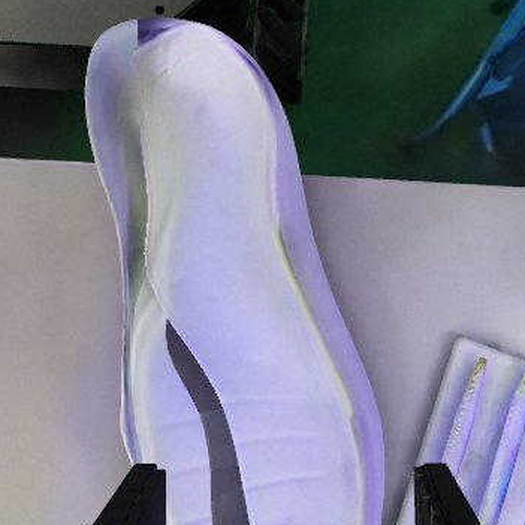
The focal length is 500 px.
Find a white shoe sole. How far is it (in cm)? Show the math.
Pixel: (226, 268)
Endpoints: (124, 313), (330, 290)
Size in pixels = sqrt((330 - 124)^2 + (313 - 290)^2) = 207 px
Actual size ≈ 8.7 cm
Depth = focal length * actual size / size in pixels = 500 * 8.7 / 207 = 21.0 cm
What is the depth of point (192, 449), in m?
0.200
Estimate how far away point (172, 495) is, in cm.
19.6
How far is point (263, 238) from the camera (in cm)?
19.7
